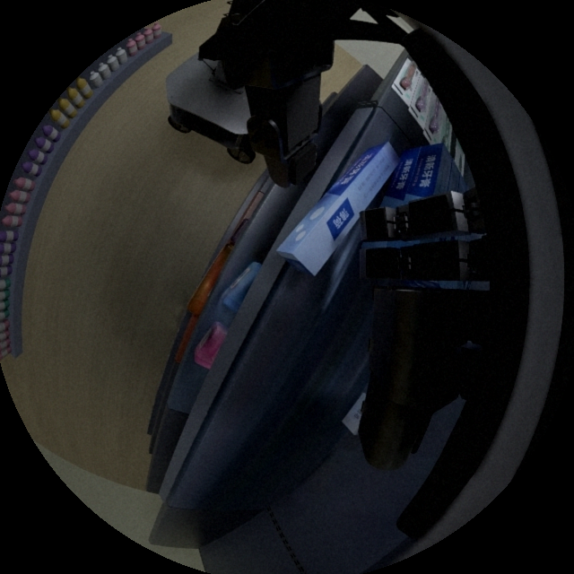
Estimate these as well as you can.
From where this photo was taken, how far away is the toothbrush pack located at (433, 127) (inches)? Format: JSON

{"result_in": 9.6}

With the surface at (385, 432) as zero, what's the depth of the surface at (274, 168) (inches)? Format: JSON

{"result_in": 2.5}

What's the distance to the toothpaste box located at (394, 194) from the camera position (inches)? Format: JSON

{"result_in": 8.7}

depth of the surface at (397, 419)
In inches, please. Format: JSON

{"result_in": 1.4}

